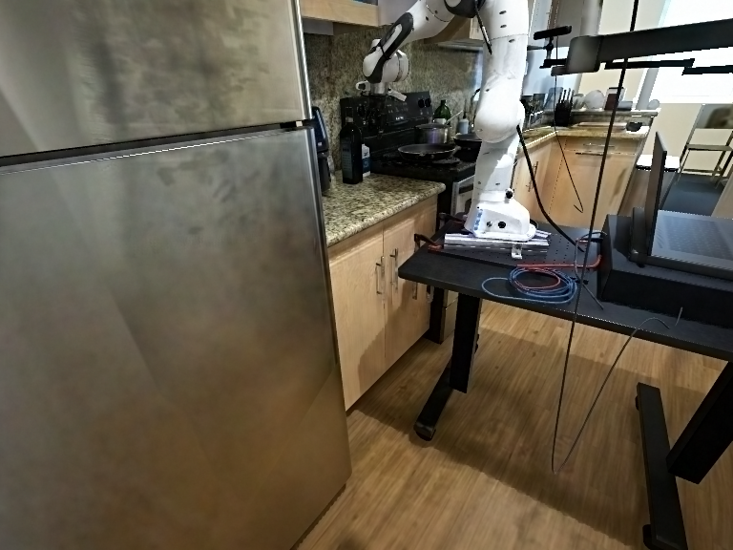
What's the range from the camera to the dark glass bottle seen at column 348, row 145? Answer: approximately 56 inches
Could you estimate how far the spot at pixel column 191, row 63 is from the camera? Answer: approximately 18 inches
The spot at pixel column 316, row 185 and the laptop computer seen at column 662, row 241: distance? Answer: approximately 35 inches
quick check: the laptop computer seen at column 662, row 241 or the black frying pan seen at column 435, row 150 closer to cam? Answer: the laptop computer
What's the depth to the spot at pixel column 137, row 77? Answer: approximately 16 inches
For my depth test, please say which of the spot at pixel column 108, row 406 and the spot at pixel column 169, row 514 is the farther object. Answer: the spot at pixel column 169, row 514
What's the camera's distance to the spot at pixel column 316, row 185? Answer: approximately 27 inches
